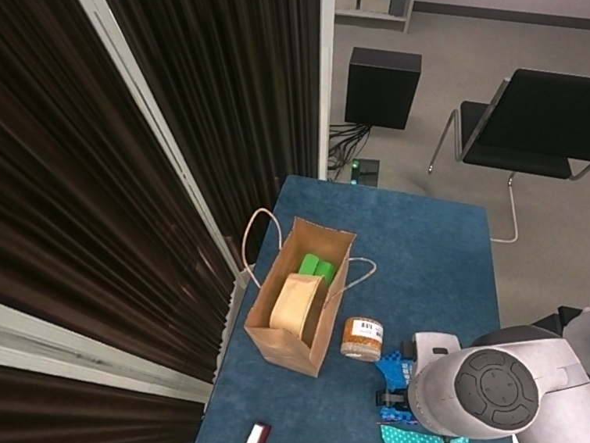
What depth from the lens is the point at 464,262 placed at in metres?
0.743

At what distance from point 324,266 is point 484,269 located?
440mm

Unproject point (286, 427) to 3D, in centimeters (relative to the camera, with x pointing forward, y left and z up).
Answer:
(57.9, 1.5, -40.2)

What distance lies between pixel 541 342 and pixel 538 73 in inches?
38.68

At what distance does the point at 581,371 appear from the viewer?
0.288 metres

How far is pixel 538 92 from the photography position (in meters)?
0.941

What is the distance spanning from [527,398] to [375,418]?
400mm

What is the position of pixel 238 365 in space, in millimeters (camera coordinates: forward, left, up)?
(652, 117, -309)

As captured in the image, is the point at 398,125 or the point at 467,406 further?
the point at 398,125

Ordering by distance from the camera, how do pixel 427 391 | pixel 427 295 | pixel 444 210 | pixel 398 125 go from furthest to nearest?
pixel 398 125 → pixel 444 210 → pixel 427 295 → pixel 427 391

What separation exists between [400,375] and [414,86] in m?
1.778

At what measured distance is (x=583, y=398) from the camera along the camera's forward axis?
270 mm

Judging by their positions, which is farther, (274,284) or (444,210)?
(444,210)

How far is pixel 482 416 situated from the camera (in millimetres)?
254

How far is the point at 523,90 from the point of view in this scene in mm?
949

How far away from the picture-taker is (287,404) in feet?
1.974

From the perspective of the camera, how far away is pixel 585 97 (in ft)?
2.974
